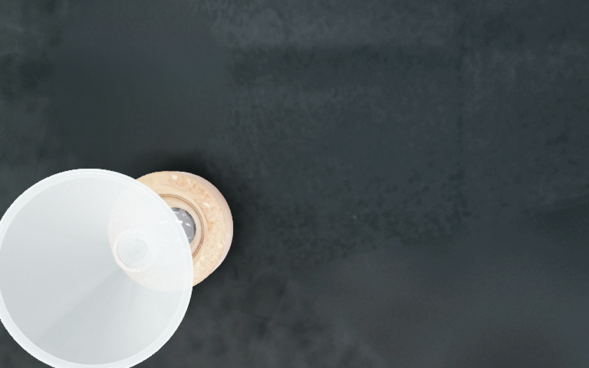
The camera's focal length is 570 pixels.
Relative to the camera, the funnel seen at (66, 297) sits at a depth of 276 mm.
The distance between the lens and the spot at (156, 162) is 401 mm.
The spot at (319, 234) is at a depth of 395 mm.
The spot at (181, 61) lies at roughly 398 mm from the camera.
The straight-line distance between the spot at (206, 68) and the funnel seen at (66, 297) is 189 mm.
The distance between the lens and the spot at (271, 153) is 396 mm.
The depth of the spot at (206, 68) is 397 mm.
